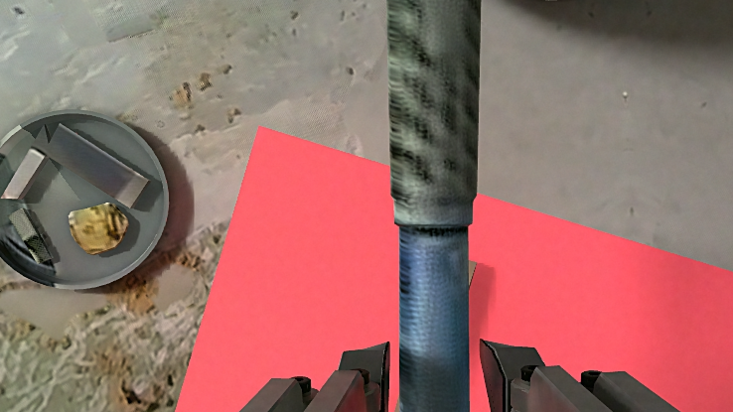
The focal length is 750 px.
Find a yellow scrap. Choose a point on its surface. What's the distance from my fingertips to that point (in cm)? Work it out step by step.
Where the fingertips would meet: at (434, 348), depth ≈ 23.5 cm
Yellow scrap: at (101, 235), depth ≈ 74.5 cm
Ahead = object depth − fingertip depth = 74.5 − 23.5 = 51.0 cm
Right of the fingertips ≈ -31.8 cm
Down from the fingertips ≈ -3.5 cm
Total distance = √(ahead² + right² + down²) = √(51.0² + (-31.8)² + (-3.5)²) = 60.2 cm
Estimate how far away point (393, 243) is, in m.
0.335
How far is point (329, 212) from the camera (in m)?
0.331
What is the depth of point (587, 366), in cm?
35.0
